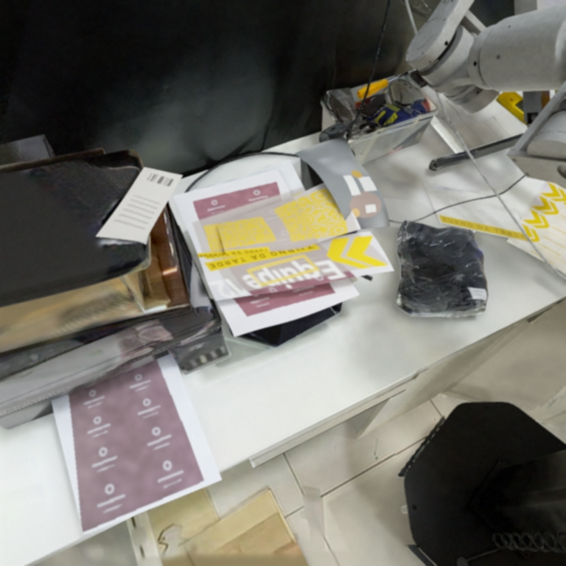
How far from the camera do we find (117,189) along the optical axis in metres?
0.51

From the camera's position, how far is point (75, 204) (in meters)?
0.50

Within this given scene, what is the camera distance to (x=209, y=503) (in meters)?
1.40

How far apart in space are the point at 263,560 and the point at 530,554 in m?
0.75

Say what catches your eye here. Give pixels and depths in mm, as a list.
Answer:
- printed sheet (260, 226): 747 mm
- dark wrapped garment (445, 273): 828 mm
- grey sheet (331, 155): 818 mm

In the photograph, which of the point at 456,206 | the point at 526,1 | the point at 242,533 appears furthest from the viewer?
the point at 242,533

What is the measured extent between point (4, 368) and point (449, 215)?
0.91 metres

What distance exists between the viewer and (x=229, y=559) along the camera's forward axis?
1315mm

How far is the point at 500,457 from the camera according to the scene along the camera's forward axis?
4.046 feet

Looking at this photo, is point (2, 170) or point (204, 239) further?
point (204, 239)

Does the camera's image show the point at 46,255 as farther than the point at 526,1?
No

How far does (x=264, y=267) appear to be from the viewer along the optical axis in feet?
2.29

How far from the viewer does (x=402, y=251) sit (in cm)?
87.6

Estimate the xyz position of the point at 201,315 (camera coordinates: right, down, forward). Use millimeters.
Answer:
(-126, 50, 658)

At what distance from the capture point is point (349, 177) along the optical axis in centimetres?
77.4

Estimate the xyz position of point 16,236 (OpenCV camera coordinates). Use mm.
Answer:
(-302, -52, 481)

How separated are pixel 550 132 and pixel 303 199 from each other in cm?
43.5

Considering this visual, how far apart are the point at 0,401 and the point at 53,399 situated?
0.402 feet
